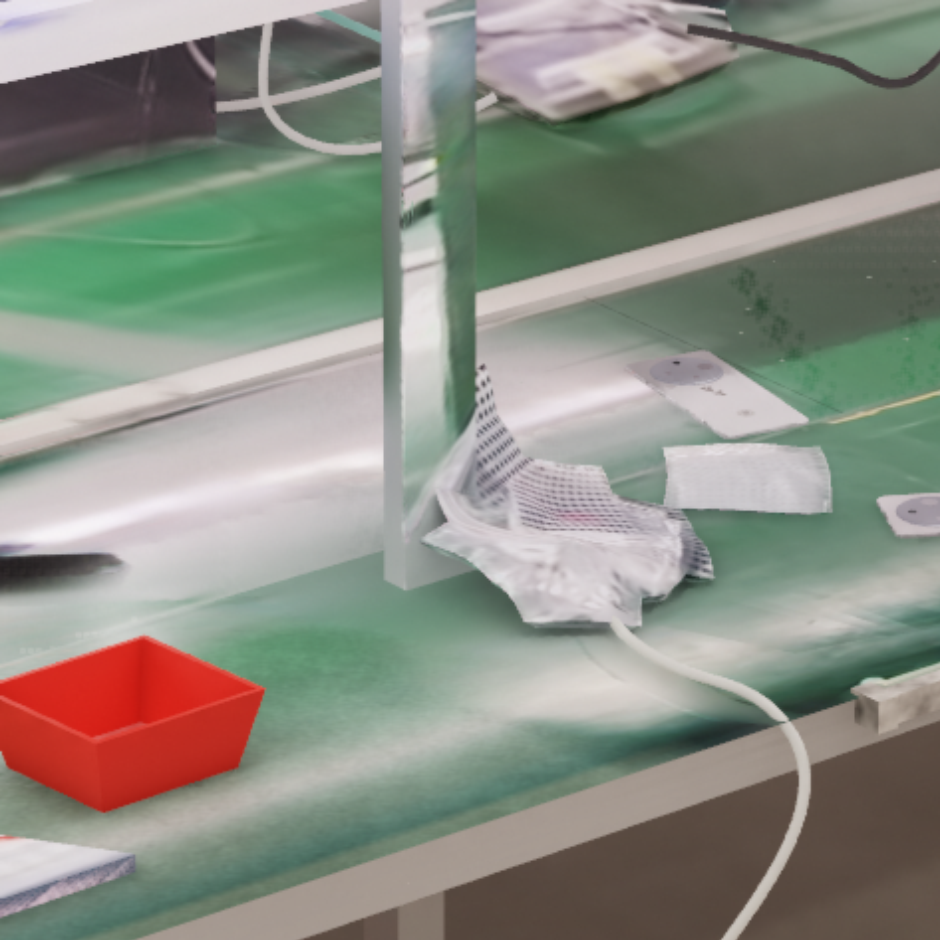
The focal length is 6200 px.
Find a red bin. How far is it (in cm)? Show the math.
Position in the image: (146, 732)
Edge pixels: (5, 761), (252, 683)
Span in pixels = √((252 − 5)² + (761 − 683)²) = 259 px
Physical span ≈ 16.2 cm
Distance = focal length × physical span / span in pixels = 6200 × 16.2 / 259 = 387.8 cm
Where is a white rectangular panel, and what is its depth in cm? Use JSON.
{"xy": [728, 412], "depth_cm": 451.4}
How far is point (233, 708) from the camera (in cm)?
390.1
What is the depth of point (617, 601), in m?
4.165
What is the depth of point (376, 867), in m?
3.827
